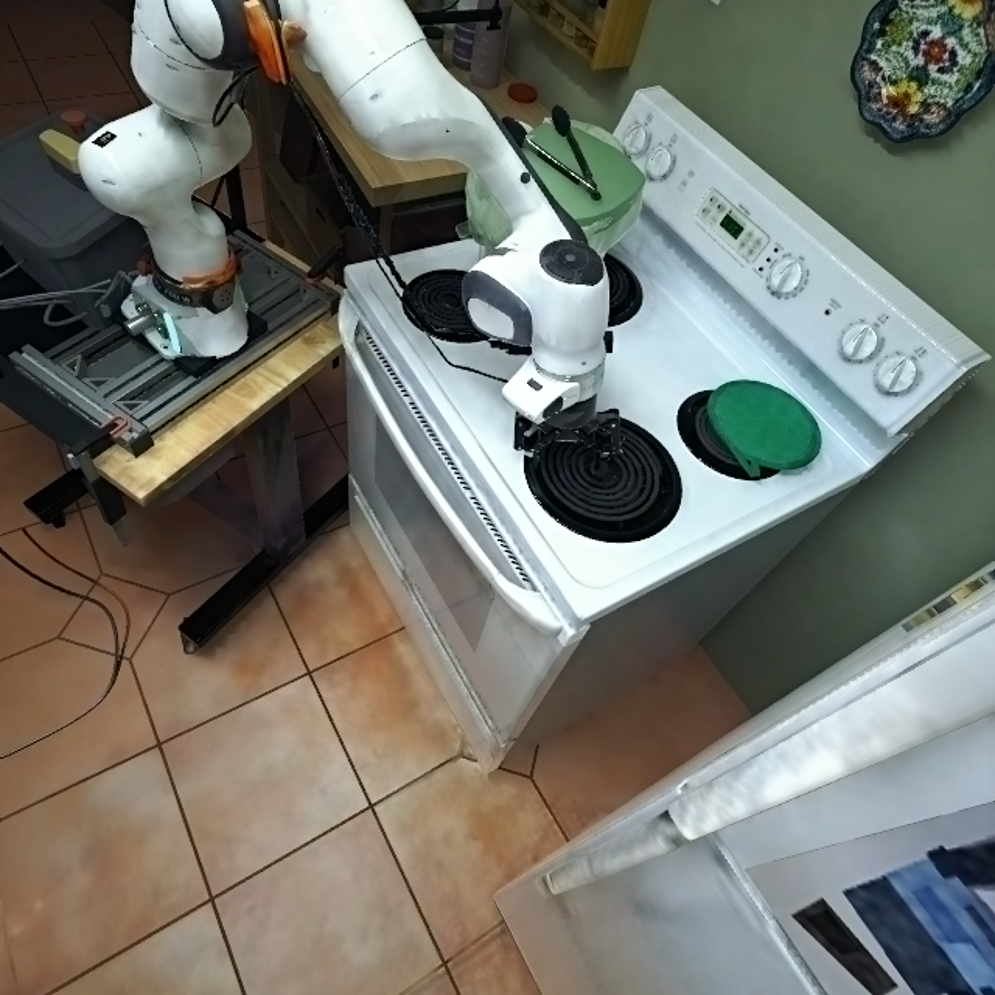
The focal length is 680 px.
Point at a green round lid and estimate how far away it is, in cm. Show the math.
Location: (747, 429)
Endpoints: (729, 382), (799, 467)
Span in the image = √((799 − 729)² + (467 − 382)²) = 110 px
True span ≈ 19.1 cm
Distance = focal length × true span ÷ span in the image = 680 × 19.1 ÷ 110 = 118.1 cm
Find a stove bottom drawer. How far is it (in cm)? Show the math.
Location: (473, 728)
Endpoints: (348, 491), (502, 760)
Span in the image = √((502 − 348)² + (760 − 491)²) = 310 px
True span ≈ 76.2 cm
Distance = focal length × true span ÷ span in the image = 680 × 76.2 ÷ 310 = 167.1 cm
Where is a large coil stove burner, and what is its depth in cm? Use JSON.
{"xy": [608, 496], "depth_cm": 100.0}
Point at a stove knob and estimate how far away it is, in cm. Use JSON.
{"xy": [904, 370], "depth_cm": 97.4}
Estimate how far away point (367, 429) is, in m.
1.428
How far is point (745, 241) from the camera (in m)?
1.133
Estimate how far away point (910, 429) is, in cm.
105.4
